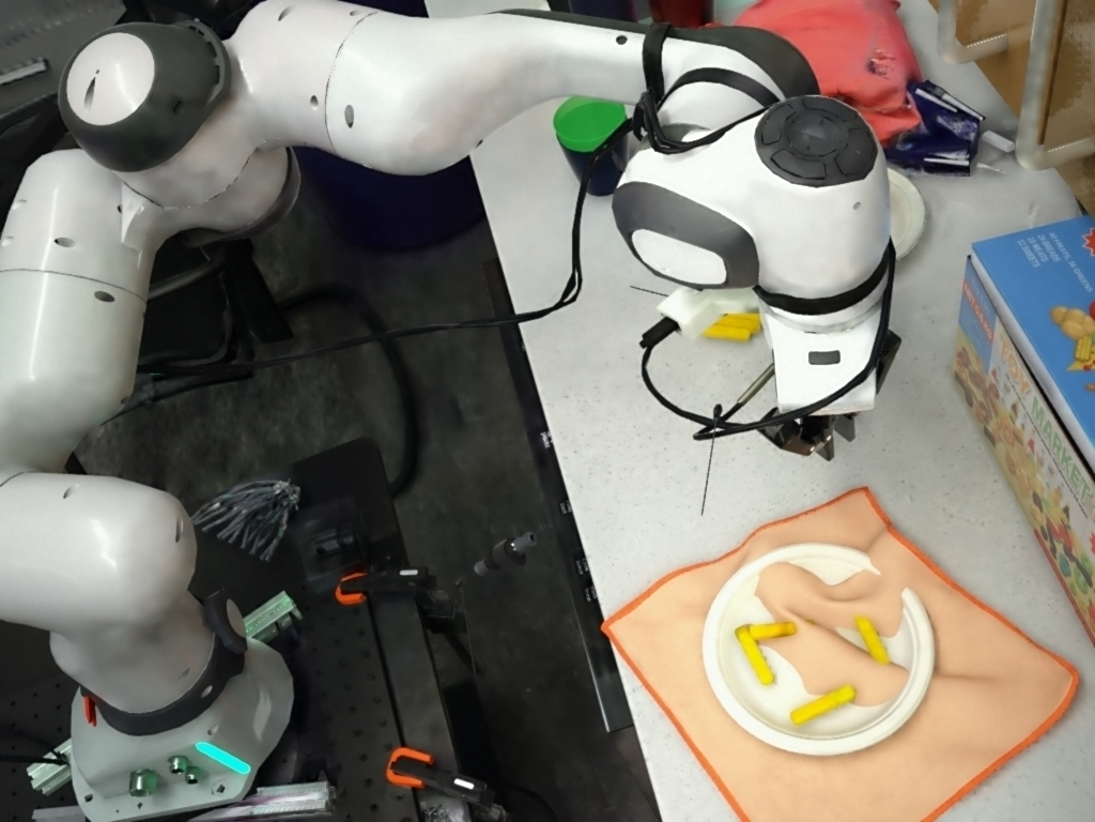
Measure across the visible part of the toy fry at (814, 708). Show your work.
Real size ≈ 5.4 cm
Edges: (791, 720), (854, 690)
Apparent size = √((854 - 791)² + (720 - 690)²) = 70 px
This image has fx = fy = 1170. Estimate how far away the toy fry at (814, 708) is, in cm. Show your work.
Distance = focal length · real size / apparent size = 1170 · 5.4 / 70 = 90.3 cm
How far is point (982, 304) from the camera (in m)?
0.935
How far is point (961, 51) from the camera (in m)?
0.543
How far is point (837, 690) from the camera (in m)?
0.910
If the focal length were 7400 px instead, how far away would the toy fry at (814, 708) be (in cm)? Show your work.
Distance = focal length · real size / apparent size = 7400 · 5.4 / 70 = 570.9 cm
